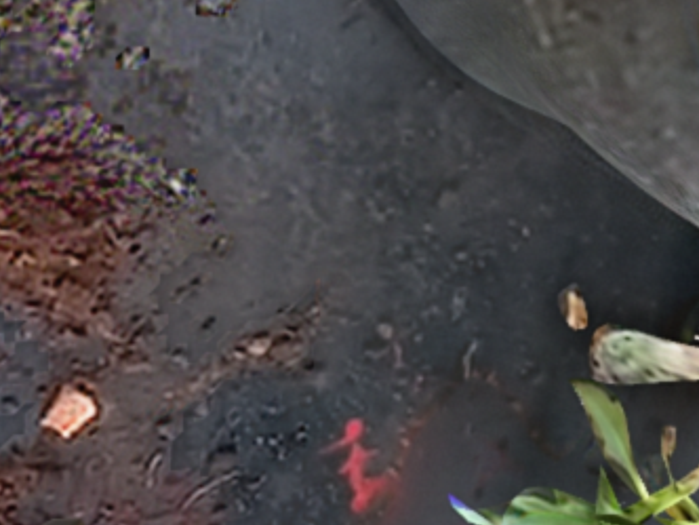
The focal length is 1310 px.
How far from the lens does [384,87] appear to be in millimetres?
378

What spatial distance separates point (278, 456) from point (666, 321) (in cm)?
14.0

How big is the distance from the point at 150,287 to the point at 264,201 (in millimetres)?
40

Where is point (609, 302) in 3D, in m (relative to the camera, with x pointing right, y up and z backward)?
(0.085, -0.013, -0.430)

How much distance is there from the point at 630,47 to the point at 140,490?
0.725ft

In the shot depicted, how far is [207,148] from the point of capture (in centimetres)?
36.3

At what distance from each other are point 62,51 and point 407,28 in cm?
9.9

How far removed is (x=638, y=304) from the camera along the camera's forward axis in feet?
1.427

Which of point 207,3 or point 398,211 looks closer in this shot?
point 207,3

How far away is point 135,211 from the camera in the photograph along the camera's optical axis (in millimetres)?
358

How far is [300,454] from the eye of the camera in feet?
1.317

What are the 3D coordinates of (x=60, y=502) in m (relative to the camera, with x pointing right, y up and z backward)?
(-0.082, -0.068, -0.374)

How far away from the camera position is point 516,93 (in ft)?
1.127

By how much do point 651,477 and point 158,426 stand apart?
0.180m

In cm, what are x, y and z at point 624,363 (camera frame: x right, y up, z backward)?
(8.8, -3.2, -42.2)

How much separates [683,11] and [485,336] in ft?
0.743

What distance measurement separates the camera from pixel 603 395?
1.295 ft

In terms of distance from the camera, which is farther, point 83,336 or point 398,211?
point 398,211

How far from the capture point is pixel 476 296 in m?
0.410

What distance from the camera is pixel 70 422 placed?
1.180ft
